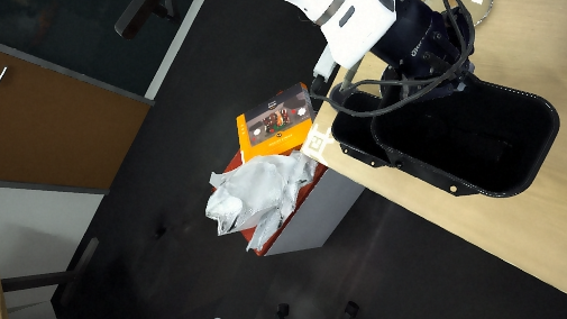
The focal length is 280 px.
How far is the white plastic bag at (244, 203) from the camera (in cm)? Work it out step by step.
Physical size ≈ 31.6 cm
Opposite edges: (225, 233), (276, 155)
Size in pixels = √((276 − 225)² + (233 − 155)²) = 93 px
Depth = focal length × physical size ÷ size in pixels = 280 × 31.6 ÷ 93 = 95.1 cm
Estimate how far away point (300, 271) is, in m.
1.55
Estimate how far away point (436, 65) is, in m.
0.32
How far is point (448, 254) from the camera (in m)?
1.23
